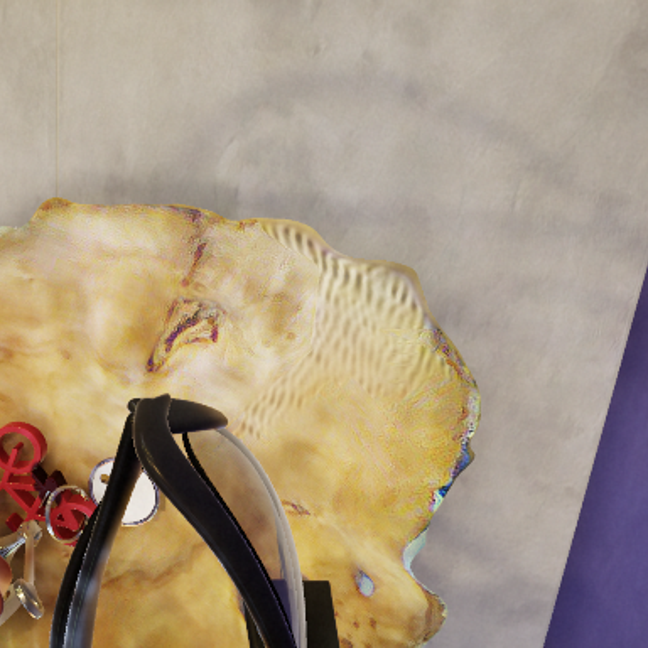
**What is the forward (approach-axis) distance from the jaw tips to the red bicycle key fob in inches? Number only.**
3.4

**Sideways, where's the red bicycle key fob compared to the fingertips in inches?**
3.5 to the left

